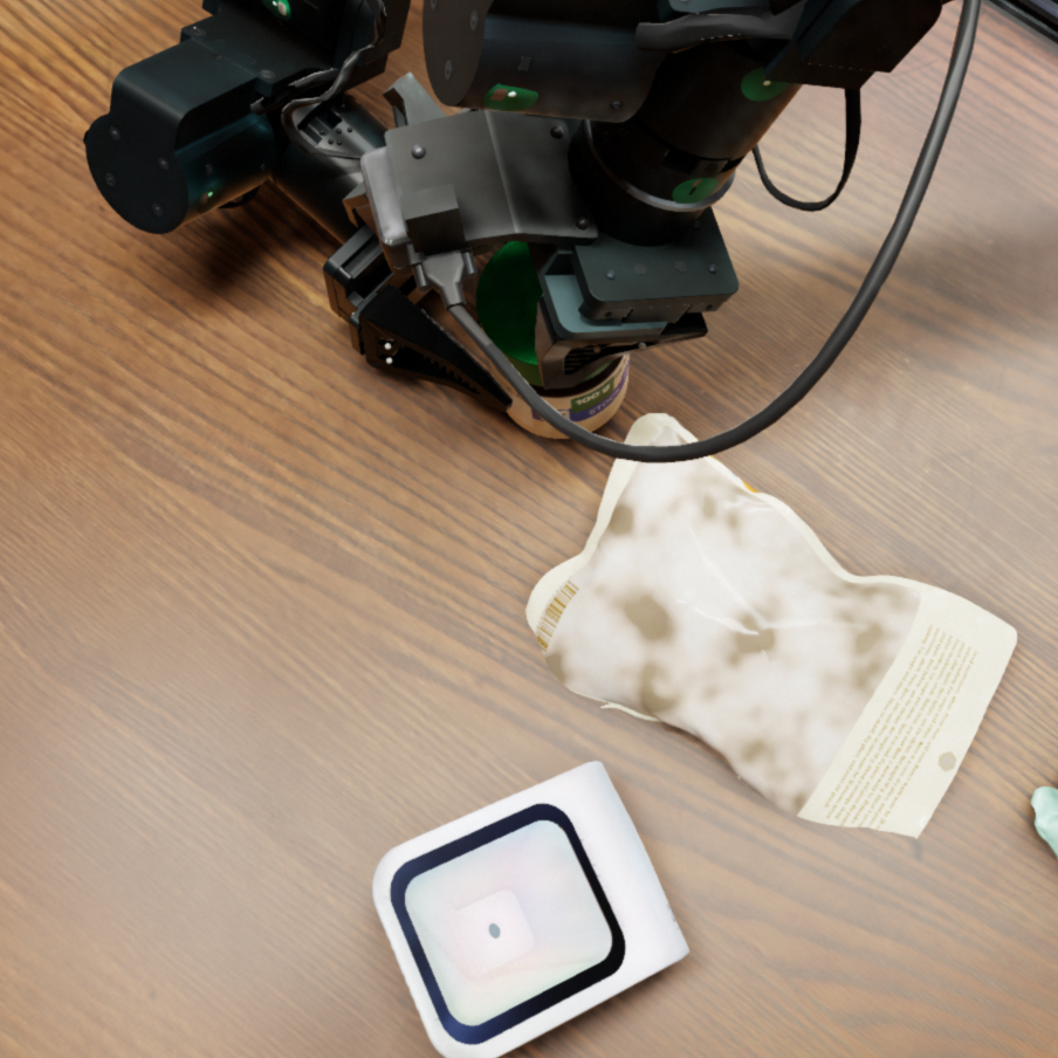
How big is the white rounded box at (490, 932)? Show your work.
True size ≈ 11.5 cm
Endpoints: (401, 972), (651, 862)
Size in pixels = √((651 − 401)² + (972 − 862)²) = 273 px
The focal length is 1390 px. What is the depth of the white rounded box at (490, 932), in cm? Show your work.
Depth = focal length × true size / size in pixels = 1390 × 11.5 / 273 = 58.6 cm
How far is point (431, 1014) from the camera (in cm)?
52.6
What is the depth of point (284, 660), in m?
0.658
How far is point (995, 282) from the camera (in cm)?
72.6
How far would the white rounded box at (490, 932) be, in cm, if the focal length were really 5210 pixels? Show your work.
Depth = focal length × true size / size in pixels = 5210 × 11.5 / 273 = 219.5 cm
